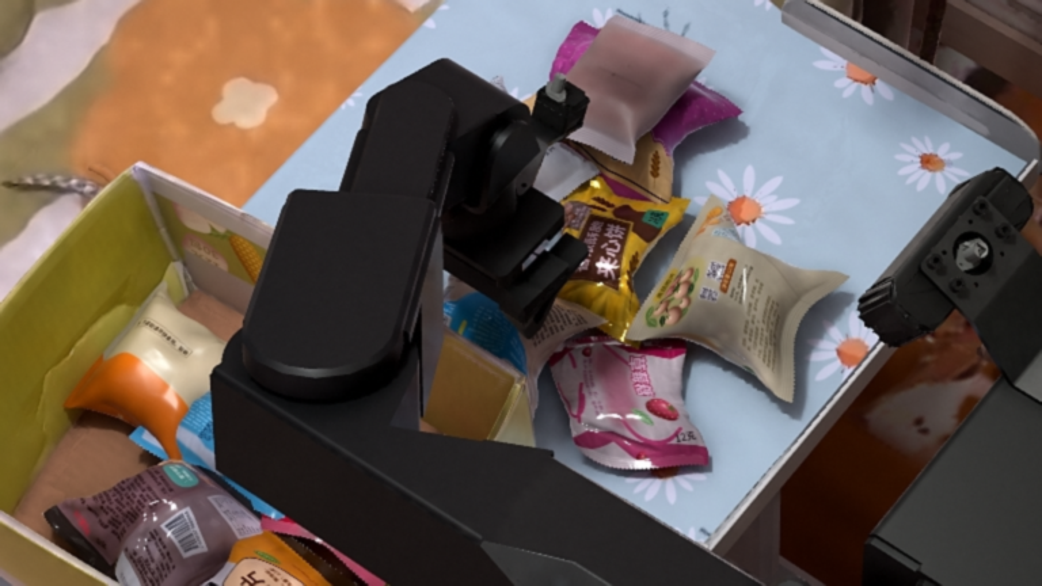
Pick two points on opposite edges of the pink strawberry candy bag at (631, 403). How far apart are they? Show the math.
True span ≈ 7.5 cm
Edges: (568, 416), (681, 393)
Span in the image = √((681 − 568)² + (416 − 393)²) = 115 px
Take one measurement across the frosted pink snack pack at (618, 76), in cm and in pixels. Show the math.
True span ≈ 6.8 cm
Edges: (585, 51), (666, 113)
Span in the image = √((666 − 585)² + (113 − 51)²) = 102 px
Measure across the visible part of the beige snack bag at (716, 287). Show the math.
True span ≈ 9.7 cm
Edges: (668, 266), (799, 325)
Span in the image = √((799 − 668)² + (325 − 266)²) = 144 px
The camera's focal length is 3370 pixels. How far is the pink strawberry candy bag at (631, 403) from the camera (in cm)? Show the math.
Depth = focal length × true span / span in the image = 3370 × 7.5 / 115 = 219.8 cm
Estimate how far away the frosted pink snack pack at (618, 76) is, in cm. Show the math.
Depth = focal length × true span / span in the image = 3370 × 6.8 / 102 = 224.7 cm
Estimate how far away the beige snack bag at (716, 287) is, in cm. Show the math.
Depth = focal length × true span / span in the image = 3370 × 9.7 / 144 = 227.0 cm
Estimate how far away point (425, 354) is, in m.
1.773
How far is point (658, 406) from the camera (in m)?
2.139
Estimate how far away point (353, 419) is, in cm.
166.5
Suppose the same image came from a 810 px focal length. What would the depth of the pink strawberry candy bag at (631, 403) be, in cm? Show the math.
Depth = focal length × true span / span in the image = 810 × 7.5 / 115 = 52.8 cm
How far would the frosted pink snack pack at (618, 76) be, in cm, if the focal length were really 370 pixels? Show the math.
Depth = focal length × true span / span in the image = 370 × 6.8 / 102 = 24.7 cm
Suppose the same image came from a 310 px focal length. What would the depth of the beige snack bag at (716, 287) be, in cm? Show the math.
Depth = focal length × true span / span in the image = 310 × 9.7 / 144 = 20.9 cm
